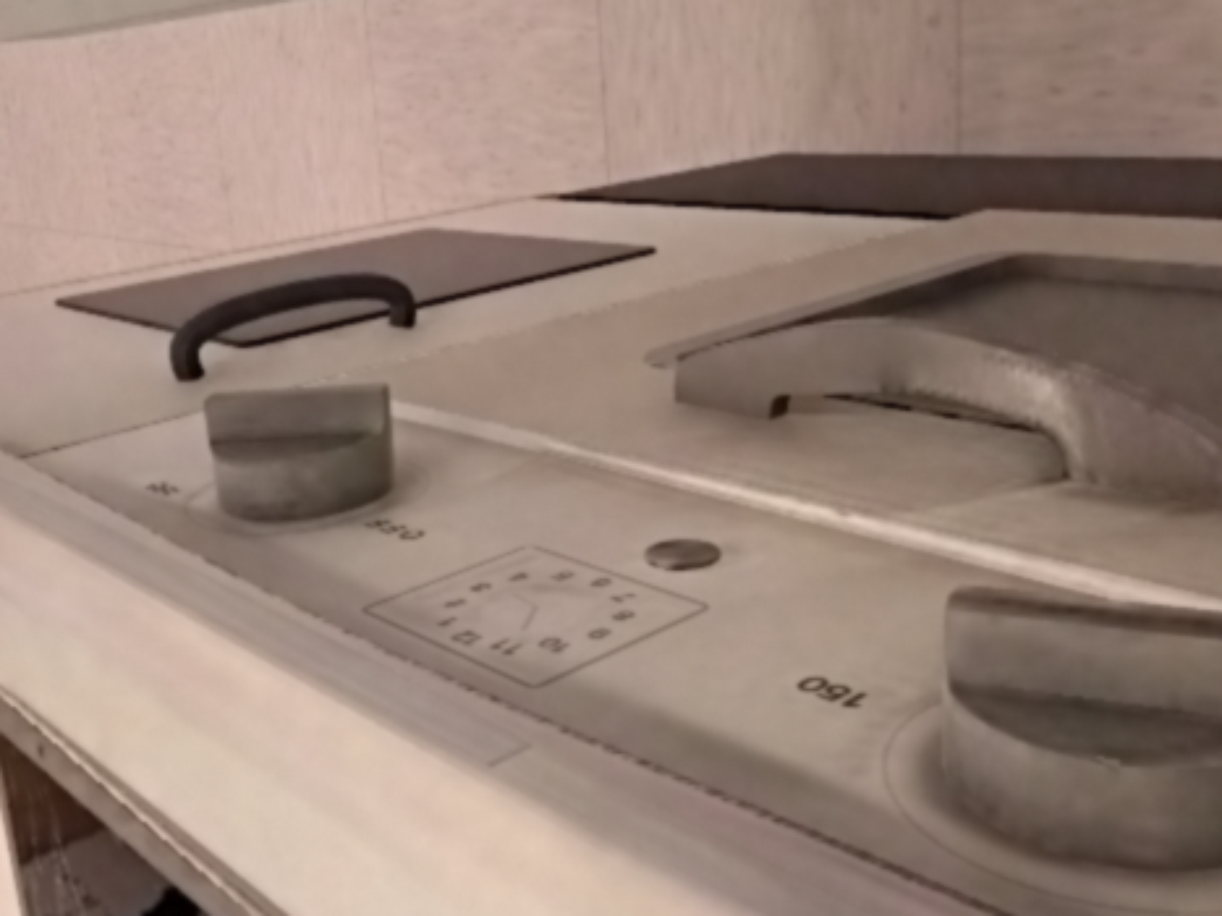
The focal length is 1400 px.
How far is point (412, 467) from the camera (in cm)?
31.6
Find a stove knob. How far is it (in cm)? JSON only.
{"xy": [1163, 781], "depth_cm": 14.8}
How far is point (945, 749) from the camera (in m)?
0.171
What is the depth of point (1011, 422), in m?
0.291
